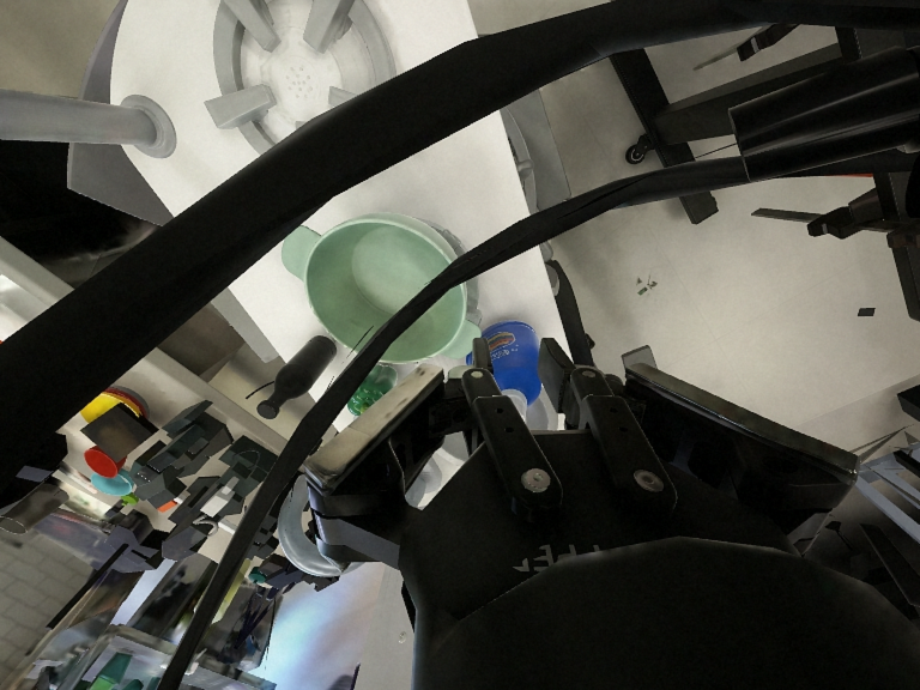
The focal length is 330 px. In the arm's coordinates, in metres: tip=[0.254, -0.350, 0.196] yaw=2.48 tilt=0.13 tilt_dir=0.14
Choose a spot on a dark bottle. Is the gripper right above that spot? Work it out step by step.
Dark bottle: at (284, 391)
Where the gripper would land: (500, 269)
Gap right in the image ≈ -0.183 m
Gap up in the image ≈ -0.088 m
Image right, in the arm's axes = (cos(yaw), sin(yaw)) = (cos(2.48), sin(2.48)) = (-0.789, 0.614)
Image up, in the arm's axes = (-sin(yaw), cos(yaw)) = (-0.614, -0.789)
Move = gap right × image right + gap up × image up = -0.183 × (-0.789, 0.614) + (-0.088) × (-0.614, -0.789) = (0.198, -0.043) m
Goal = tip + move = (0.254, -0.350) + (0.198, -0.043) = (0.452, -0.393) m
Distance to move = √(0.198² + (-0.043)²) = 0.203 m
Lined up (within 0.02 m)? 0.203 ≥ 0.02, so no
